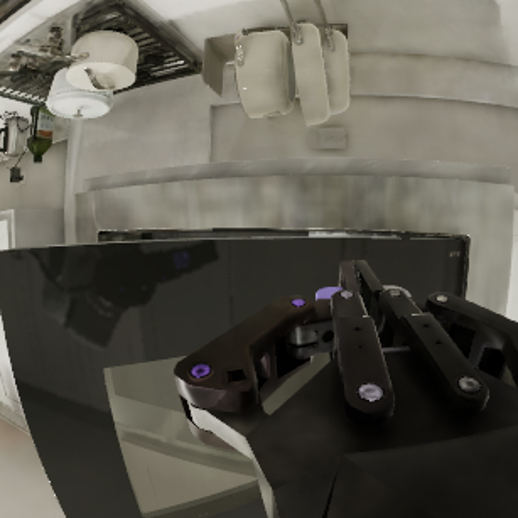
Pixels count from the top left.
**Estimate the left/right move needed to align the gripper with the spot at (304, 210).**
11mm left.

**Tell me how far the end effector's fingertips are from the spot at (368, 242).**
155mm.

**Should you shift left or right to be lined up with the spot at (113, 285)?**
Left.

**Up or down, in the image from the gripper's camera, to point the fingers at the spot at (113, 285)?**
Down.

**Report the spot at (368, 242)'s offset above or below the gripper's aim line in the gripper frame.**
31mm down.

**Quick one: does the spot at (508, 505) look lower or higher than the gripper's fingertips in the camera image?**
Lower.

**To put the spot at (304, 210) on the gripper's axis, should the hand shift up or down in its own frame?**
Down.

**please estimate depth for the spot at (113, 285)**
196mm.

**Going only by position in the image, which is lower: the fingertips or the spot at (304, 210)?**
The fingertips.

